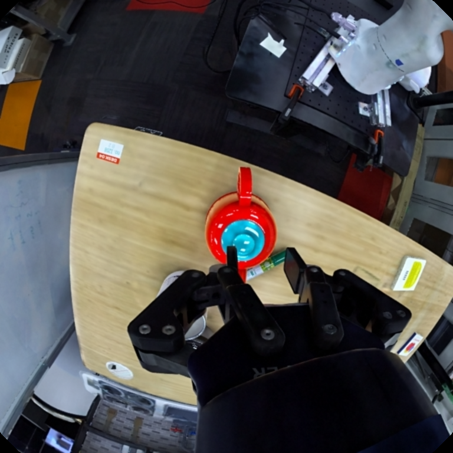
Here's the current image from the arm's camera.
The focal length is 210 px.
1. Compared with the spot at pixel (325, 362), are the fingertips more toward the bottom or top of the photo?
Top
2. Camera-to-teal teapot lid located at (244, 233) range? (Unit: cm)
26.4 cm
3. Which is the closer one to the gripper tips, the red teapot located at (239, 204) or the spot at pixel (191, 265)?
The red teapot located at (239, 204)
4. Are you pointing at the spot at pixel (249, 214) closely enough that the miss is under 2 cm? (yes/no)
Yes
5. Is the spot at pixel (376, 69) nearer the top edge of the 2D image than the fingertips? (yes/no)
Yes
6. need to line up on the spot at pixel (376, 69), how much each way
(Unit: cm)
26.7 cm to the right / 28.7 cm up
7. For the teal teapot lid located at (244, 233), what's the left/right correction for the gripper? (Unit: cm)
0.5 cm to the left
